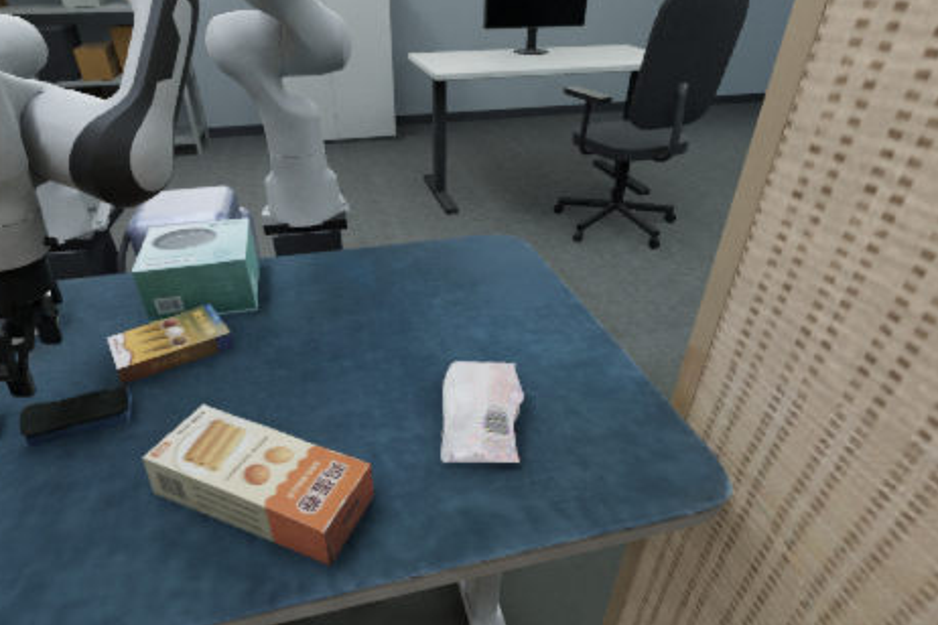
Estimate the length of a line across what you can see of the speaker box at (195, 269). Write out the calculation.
Physical size ≈ 20.2 cm
Edges: (134, 277), (257, 263)
Size in pixels = sqrt((257 - 134)^2 + (277 - 263)^2) = 124 px
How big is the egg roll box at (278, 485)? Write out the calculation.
Physical size ≈ 22.7 cm
Edges: (163, 438), (358, 518)
Size in pixels = sqrt((358 - 163)^2 + (518 - 438)^2) = 211 px
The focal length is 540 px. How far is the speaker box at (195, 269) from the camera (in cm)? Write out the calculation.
Distance from the camera = focal length * physical size / size in pixels = 540 * 20.2 / 124 = 88.0 cm
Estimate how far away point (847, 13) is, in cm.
44.6
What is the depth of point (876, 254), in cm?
45.1
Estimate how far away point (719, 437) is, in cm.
67.2
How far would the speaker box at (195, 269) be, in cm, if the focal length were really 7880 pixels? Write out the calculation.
Distance from the camera = focal length * physical size / size in pixels = 7880 * 20.2 / 124 = 1283.7 cm
